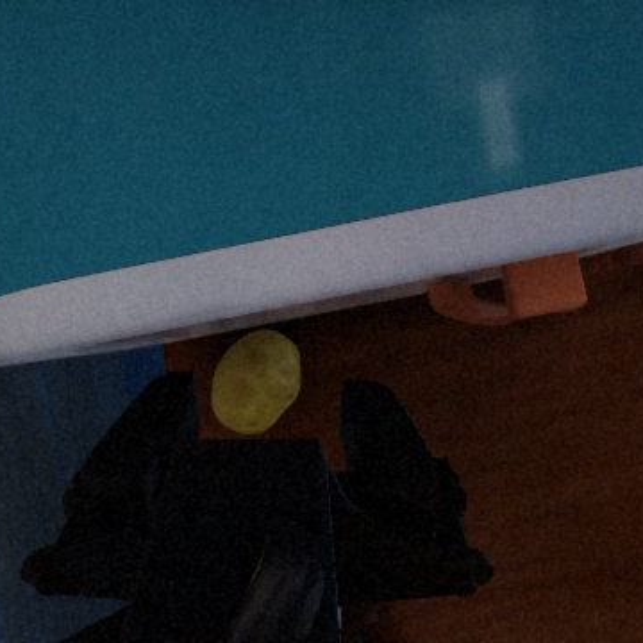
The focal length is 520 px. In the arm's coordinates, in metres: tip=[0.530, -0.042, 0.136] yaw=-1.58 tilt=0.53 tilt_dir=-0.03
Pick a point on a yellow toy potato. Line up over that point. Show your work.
Yellow toy potato: pixel (243, 400)
Spot straight below the gripper: (273, 387)
Offset right in the image ≈ -0.012 m
Offset up in the image ≈ -0.005 m
Image right, in the arm's axes = (cos(yaw), sin(yaw)) = (cos(-1.58), sin(-1.58)) = (-0.009, -1.000)
Image up, in the arm's axes = (-sin(yaw), cos(yaw)) = (1.000, -0.009)
Move = offset right × image right + offset up × image up = -0.012 × (-0.009, -1.000) + (-0.005) × (1.000, -0.009) = (-0.005, 0.012) m
New position = tip + move = (0.530, -0.042) + (-0.005, 0.012) = (0.525, -0.030) m
Length of the move = √((-0.005)² + 0.012²) = 0.013 m
Already lined up (within 0.02 m)? 0.013 < 0.02, so yes
